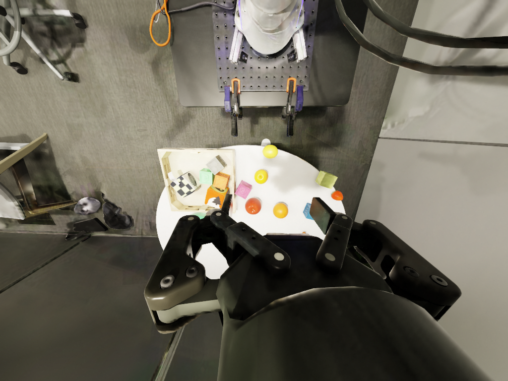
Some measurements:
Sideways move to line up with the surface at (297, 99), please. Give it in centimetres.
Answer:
13.7 cm right
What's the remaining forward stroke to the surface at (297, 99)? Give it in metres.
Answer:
0.394 m
